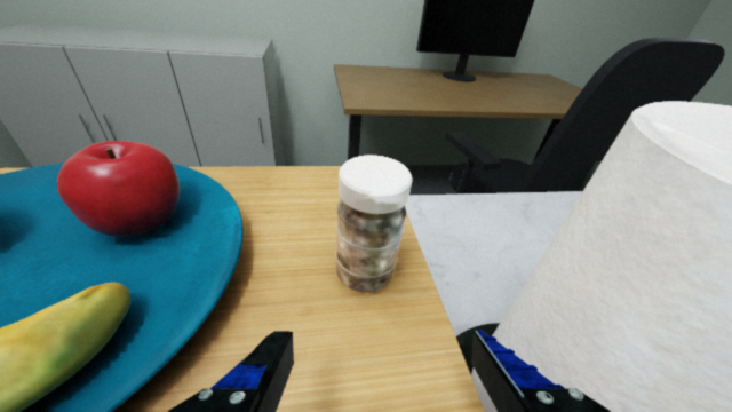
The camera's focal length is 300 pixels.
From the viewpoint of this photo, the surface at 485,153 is 1.107 m away.
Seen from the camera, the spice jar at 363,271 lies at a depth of 0.196 m.
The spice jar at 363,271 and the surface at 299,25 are 1.903 m apart.
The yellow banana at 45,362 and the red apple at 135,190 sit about 0.107 m from each other.
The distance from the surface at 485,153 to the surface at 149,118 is 1.559 m.
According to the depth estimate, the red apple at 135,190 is 0.203 m from the camera.
